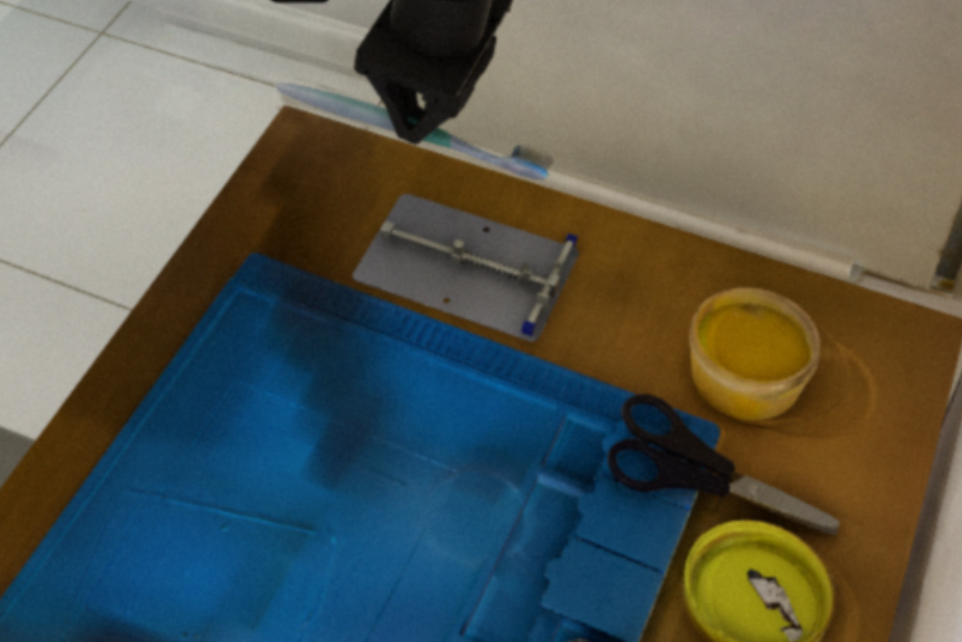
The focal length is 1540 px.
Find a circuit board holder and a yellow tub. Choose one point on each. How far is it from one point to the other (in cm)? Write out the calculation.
Circuit board holder: pixel (440, 248), depth: about 95.9 cm
Yellow tub: pixel (747, 376), depth: about 85.4 cm
Gap across the image: about 17.2 cm
Depth gap = 95.9 - 85.4 = 10.5 cm
Straight-line distance = sqrt(gap across the image^2 + depth gap^2) = sqrt(17.2^2 + 10.5^2) = 20.2 cm
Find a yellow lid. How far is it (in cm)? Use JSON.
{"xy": [734, 627], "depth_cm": 77.4}
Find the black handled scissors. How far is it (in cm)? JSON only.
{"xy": [666, 468], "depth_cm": 81.5}
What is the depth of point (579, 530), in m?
0.802
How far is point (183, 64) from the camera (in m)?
2.222
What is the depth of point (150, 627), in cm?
78.6
